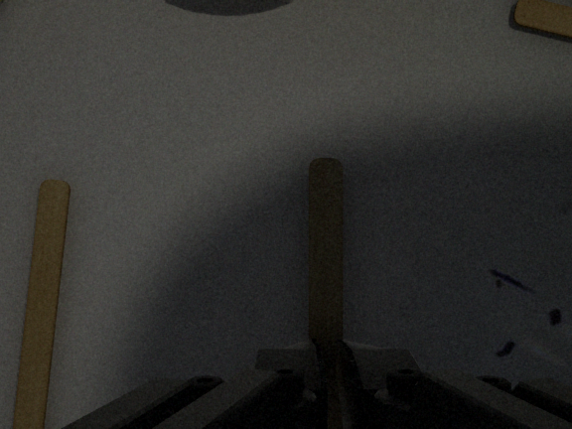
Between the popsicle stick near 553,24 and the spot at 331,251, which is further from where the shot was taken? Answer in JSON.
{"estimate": "popsicle stick near 553,24"}
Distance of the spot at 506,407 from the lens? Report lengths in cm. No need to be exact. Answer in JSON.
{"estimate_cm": 9}
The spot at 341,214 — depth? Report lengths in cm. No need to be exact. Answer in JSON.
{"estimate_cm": 18}
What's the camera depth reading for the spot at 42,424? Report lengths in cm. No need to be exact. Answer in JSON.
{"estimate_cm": 21}
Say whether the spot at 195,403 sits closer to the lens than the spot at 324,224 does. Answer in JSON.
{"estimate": true}
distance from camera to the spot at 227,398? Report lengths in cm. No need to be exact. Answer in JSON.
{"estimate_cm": 10}
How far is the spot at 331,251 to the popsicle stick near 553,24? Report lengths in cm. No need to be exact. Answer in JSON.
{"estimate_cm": 10}
